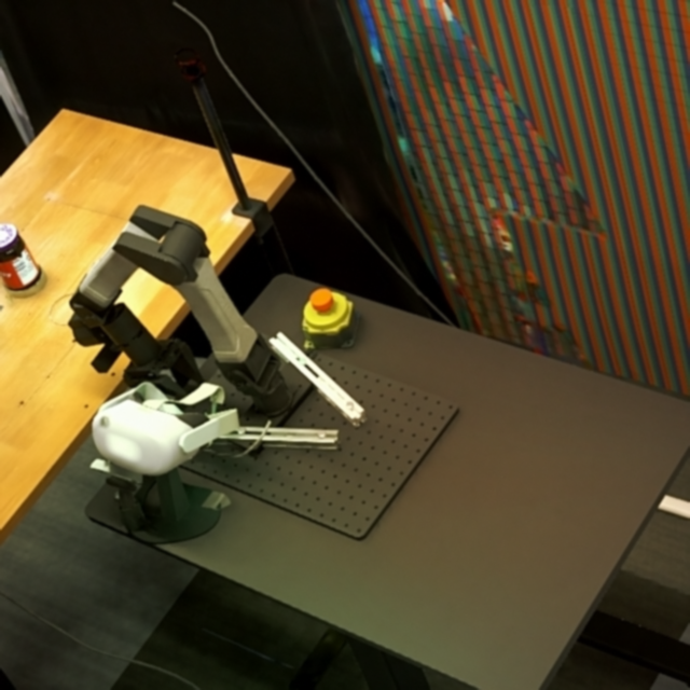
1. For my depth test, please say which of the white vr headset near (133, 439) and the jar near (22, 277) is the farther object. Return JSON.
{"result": "jar"}
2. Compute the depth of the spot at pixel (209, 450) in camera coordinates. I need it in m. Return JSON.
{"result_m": 3.47}
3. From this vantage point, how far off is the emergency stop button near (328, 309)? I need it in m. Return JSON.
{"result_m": 3.58}
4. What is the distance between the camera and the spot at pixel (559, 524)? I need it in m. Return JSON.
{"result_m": 3.23}
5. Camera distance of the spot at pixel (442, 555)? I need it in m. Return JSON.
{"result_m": 3.25}
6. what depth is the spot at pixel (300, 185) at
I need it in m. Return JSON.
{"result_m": 4.24}
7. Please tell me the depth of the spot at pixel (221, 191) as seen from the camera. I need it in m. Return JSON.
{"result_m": 3.95}
